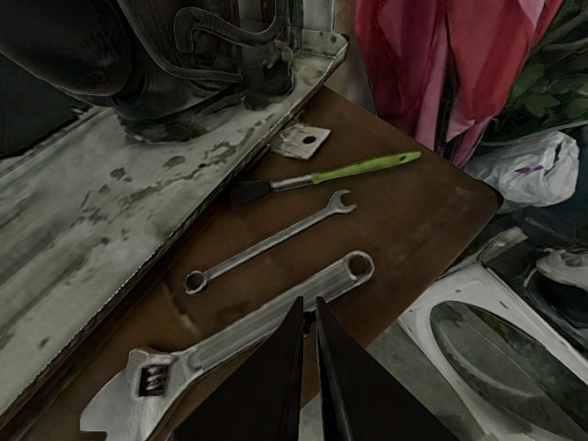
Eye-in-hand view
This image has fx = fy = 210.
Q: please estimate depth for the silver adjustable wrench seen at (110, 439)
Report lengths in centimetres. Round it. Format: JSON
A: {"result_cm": 11}
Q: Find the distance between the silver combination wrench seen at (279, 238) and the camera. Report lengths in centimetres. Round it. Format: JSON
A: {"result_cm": 16}
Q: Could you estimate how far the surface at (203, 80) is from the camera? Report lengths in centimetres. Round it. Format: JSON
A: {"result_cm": 17}
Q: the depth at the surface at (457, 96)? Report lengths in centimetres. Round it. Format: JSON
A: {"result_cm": 50}
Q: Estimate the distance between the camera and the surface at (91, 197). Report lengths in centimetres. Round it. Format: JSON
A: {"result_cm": 17}
